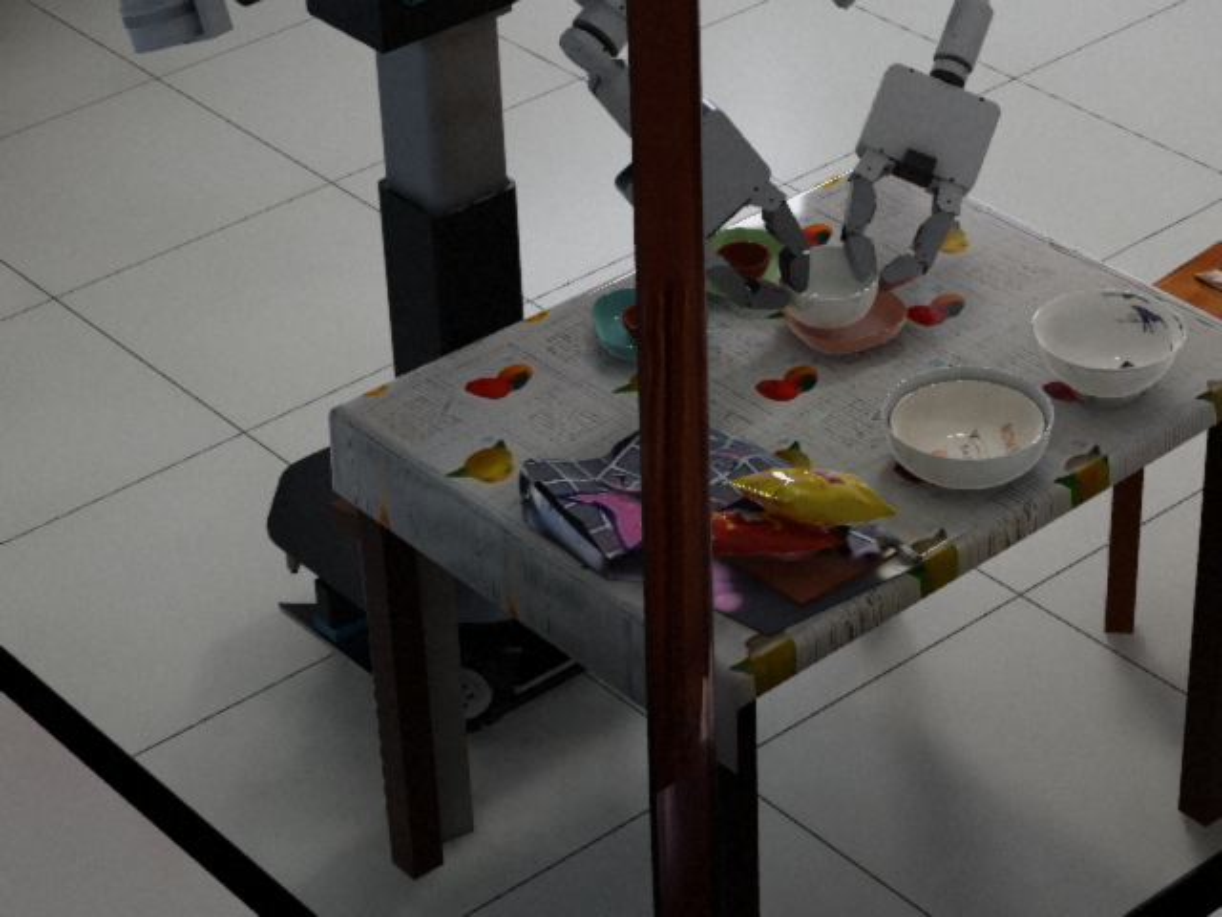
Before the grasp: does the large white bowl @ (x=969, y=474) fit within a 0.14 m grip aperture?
no
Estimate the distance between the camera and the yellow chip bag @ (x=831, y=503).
Estimated at 3.55 m.
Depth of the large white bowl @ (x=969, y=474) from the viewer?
3.69 m, roughly.
